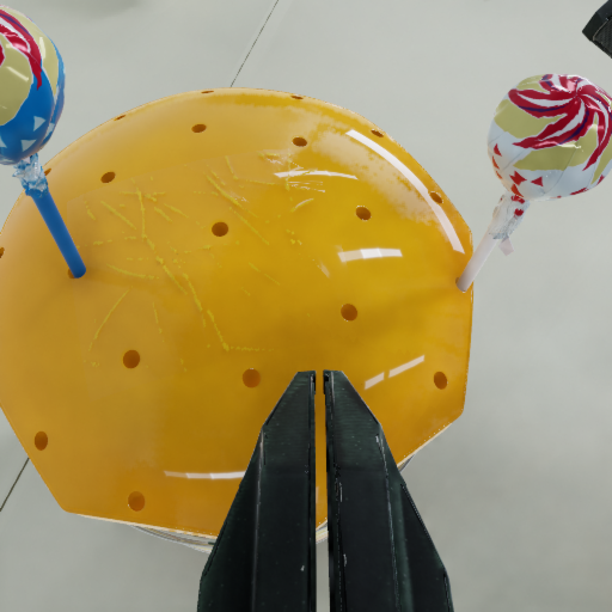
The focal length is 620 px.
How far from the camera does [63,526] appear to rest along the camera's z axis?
33.8 cm

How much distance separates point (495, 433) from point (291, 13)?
14.14 inches

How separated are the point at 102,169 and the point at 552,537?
0.303 meters

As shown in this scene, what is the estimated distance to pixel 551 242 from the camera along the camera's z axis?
41.5 centimetres

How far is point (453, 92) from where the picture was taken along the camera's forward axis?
467 mm

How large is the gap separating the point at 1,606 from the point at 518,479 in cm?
28.6

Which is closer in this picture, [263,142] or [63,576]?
[263,142]

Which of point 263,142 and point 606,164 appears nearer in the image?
point 606,164

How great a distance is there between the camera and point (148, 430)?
149mm

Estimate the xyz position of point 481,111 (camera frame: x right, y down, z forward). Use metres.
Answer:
(0.130, -0.144, 0.460)

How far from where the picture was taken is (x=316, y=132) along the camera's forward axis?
18.3cm

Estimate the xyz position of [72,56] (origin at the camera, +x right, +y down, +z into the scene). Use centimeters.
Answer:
(-17.9, -19.1, 47.6)

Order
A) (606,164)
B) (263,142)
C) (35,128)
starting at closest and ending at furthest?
(35,128) < (606,164) < (263,142)

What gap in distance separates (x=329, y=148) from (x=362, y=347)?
61mm

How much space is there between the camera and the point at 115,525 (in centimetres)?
33.9

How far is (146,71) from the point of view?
471 millimetres

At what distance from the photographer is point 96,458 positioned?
152 mm
